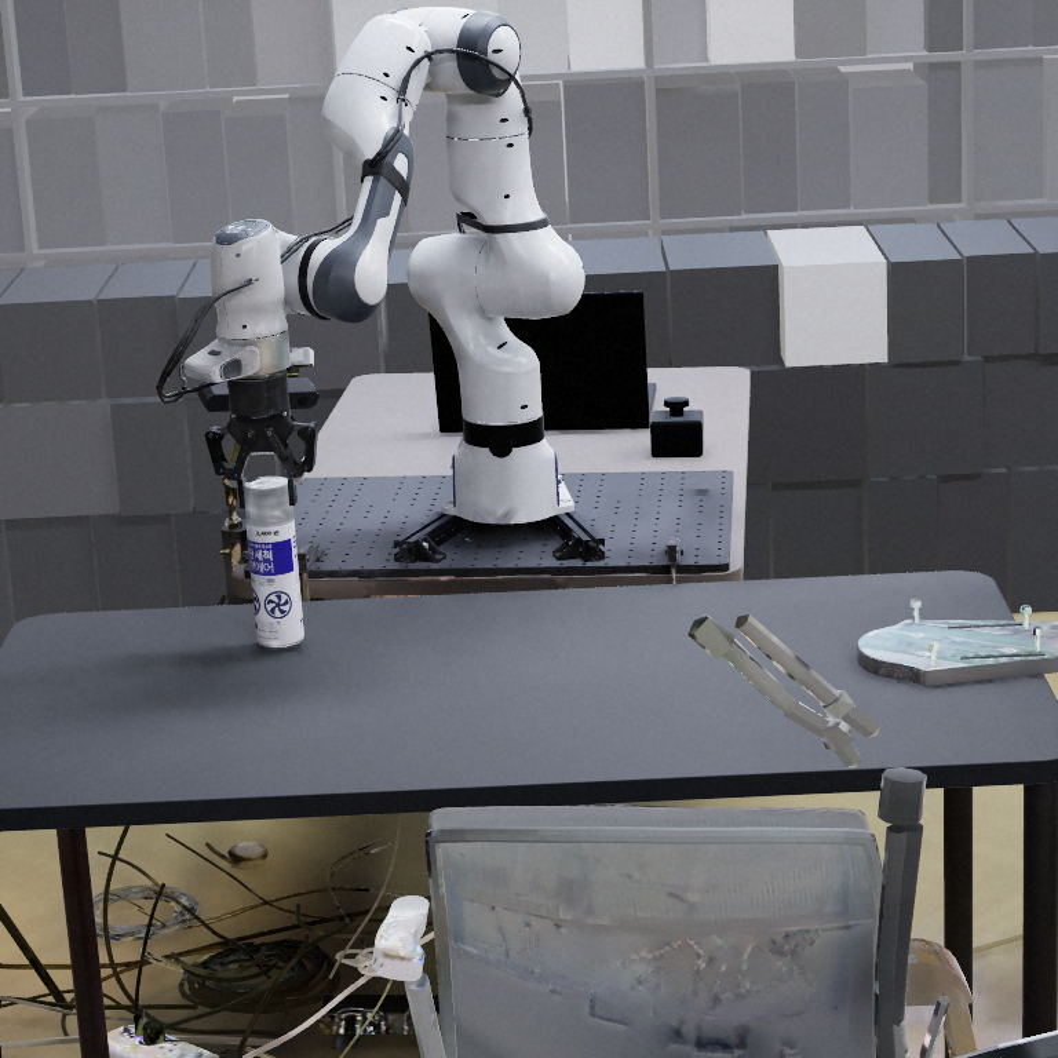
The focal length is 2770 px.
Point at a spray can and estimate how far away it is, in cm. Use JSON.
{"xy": [277, 619], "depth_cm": 347.4}
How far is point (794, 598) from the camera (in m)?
3.59
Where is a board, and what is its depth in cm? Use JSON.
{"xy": [933, 660], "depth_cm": 325.5}
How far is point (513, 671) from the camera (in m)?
3.38
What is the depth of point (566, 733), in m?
3.17
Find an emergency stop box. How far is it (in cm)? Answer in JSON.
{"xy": [689, 442], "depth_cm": 425.1}
